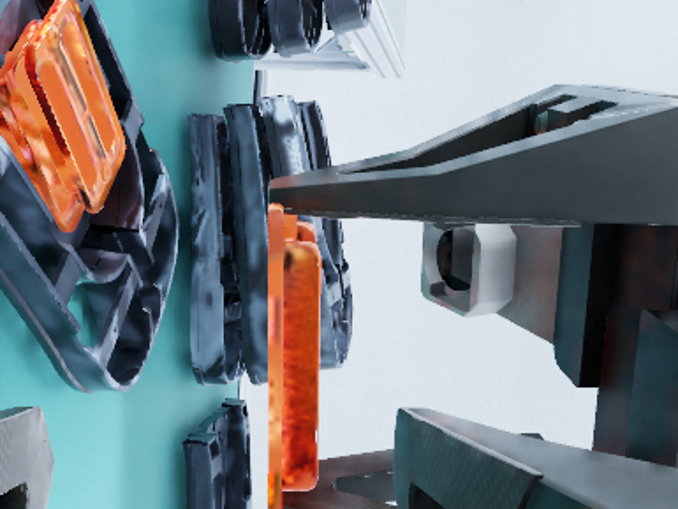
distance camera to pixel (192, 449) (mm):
463
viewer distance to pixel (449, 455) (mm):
99
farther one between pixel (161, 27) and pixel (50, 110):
pixel (161, 27)
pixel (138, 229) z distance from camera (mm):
314
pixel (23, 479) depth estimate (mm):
113
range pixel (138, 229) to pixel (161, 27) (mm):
133
